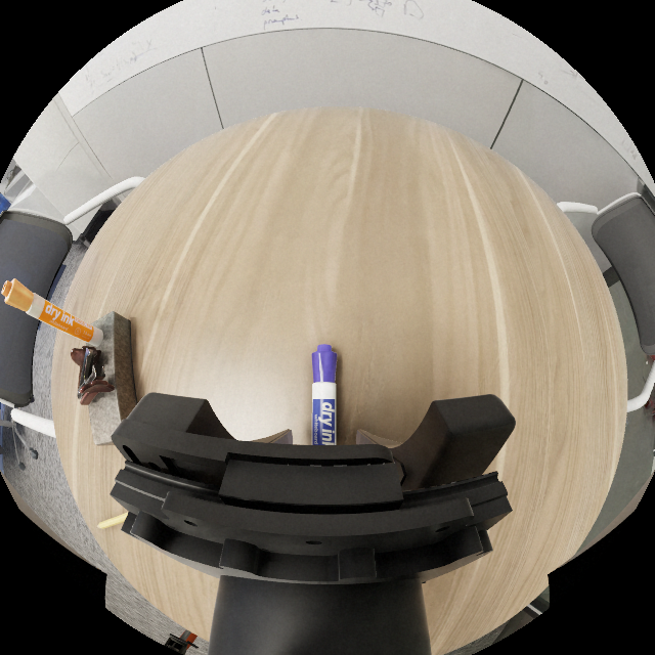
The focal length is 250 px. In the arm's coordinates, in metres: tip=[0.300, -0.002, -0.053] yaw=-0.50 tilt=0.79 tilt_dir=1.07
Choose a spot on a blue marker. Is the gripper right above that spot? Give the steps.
Blue marker: pixel (321, 393)
Going straight down, the gripper lands at: (324, 433)
Gap right in the picture ≈ -0.002 m
Gap up in the picture ≈ 0.029 m
Picture right, in the arm's axes = (cos(yaw), sin(yaw)) = (cos(-0.50), sin(-0.50)) = (0.878, -0.479)
Picture up, in the arm's axes = (-sin(yaw), cos(yaw)) = (0.479, 0.878)
Move = gap right × picture right + gap up × picture up = -0.002 × (0.878, -0.479) + 0.029 × (0.479, 0.878) = (0.012, 0.026) m
Target = tip + move = (0.300, -0.002) + (0.012, 0.026) = (0.312, 0.024) m
Length of the move = √(0.012² + 0.026²) = 0.029 m
Lined up (within 0.02 m)? 0.029 ≥ 0.02, so no
